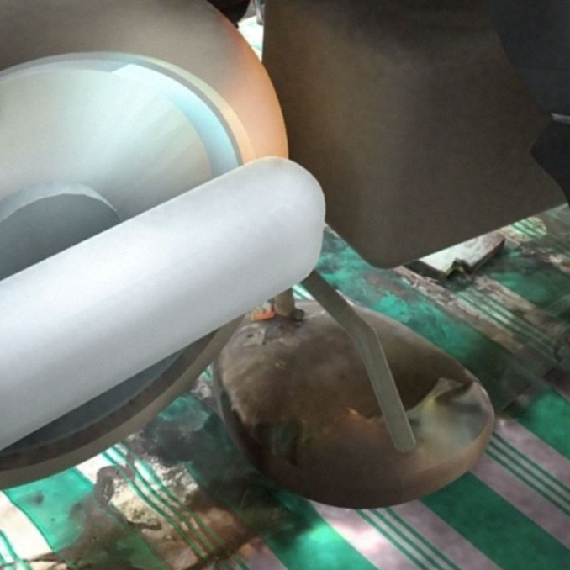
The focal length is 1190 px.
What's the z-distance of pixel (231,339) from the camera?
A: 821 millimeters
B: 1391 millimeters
B

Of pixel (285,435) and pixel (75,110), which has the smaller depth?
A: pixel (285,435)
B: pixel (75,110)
B

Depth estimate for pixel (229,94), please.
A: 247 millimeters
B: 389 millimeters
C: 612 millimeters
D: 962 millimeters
D

